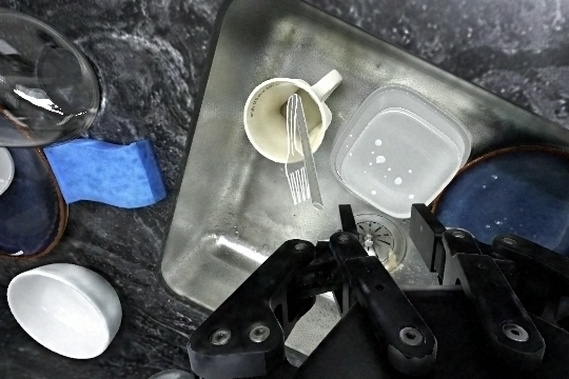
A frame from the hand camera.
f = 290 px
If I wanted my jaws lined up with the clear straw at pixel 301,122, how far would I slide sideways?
left: 5.7cm

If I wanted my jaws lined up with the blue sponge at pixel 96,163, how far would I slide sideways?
left: 27.3cm

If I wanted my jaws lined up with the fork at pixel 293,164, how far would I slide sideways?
left: 6.5cm

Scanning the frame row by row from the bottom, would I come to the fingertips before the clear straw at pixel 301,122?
yes

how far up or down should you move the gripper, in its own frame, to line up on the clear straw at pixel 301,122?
up: 3.2cm

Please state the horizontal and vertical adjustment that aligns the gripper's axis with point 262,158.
left: 12.6cm; down: 3.2cm

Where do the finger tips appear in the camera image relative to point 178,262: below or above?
above

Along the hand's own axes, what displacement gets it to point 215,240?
left: 22.1cm; down: 18.1cm; forward: 30.0cm

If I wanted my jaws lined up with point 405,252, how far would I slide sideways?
right: 10.4cm

